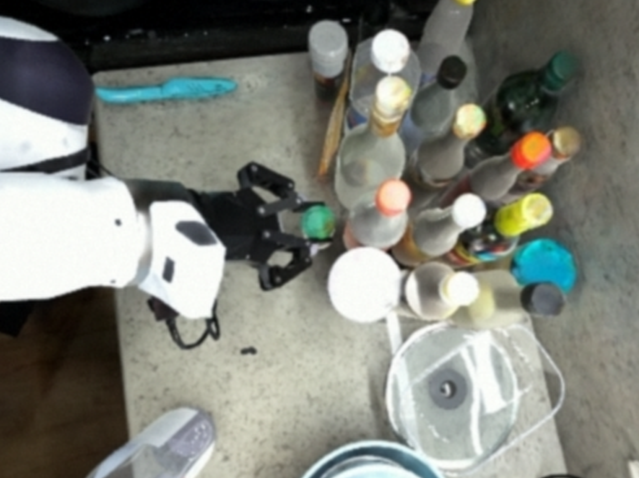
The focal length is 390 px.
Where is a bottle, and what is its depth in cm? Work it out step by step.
Pixel: (426, 171)
Opposite edges: (425, 138), (459, 172)
Size in the image = √((459 - 425)² + (172 - 138)²) = 48 px
Physical size ≈ 5.6 cm
Depth = focal length · physical size / size in the image = 390 · 5.6 / 48 = 45.5 cm
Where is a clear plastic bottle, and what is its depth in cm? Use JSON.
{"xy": [179, 441], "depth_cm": 42.5}
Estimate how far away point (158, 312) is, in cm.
38.5
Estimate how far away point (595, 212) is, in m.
0.430
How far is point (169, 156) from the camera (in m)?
0.580
